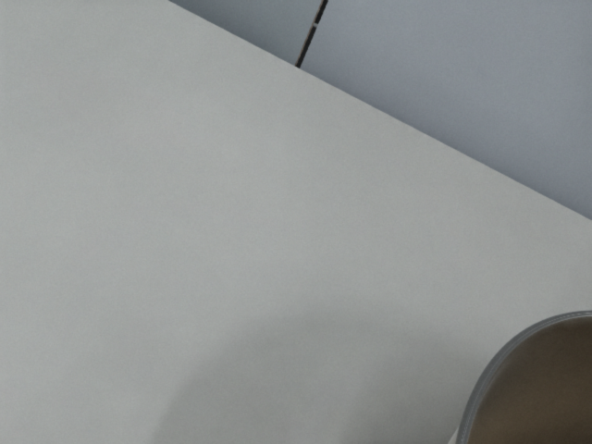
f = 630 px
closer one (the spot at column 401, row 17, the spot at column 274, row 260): the spot at column 274, row 260
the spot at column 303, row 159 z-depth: 15.6 inches
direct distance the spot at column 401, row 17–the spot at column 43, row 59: 9.0 inches
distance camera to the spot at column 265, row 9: 17.8 inches
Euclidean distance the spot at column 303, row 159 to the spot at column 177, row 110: 3.3 inches
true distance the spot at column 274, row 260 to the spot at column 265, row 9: 8.2 inches
